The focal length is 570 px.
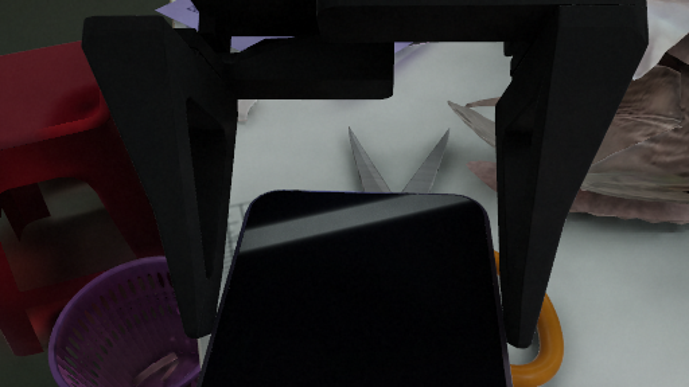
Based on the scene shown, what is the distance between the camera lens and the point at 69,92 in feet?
3.16

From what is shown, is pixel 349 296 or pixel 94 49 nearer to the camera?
pixel 94 49

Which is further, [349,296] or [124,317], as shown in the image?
[124,317]

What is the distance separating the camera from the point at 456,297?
158 mm

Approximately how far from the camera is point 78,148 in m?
0.92

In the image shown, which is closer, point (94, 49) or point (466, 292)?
point (94, 49)

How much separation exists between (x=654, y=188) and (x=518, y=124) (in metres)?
0.15

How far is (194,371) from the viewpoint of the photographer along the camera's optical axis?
2.714 feet

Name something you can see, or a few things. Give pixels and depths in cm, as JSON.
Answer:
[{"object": "purple waste basket", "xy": [139, 339], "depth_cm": 105.8}]

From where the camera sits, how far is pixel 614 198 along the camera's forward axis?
0.28 m

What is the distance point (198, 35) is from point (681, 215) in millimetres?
241

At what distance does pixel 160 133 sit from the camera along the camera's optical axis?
0.13 m

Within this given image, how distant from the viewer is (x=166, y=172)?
0.13m

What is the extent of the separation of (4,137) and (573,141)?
0.95 meters

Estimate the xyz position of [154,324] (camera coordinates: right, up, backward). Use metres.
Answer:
(-0.352, -0.242, -1.061)

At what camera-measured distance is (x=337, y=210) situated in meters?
0.18

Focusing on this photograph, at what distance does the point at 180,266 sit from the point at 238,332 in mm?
26

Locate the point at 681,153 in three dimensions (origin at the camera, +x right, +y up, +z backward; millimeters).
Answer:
(173, 20, -295)
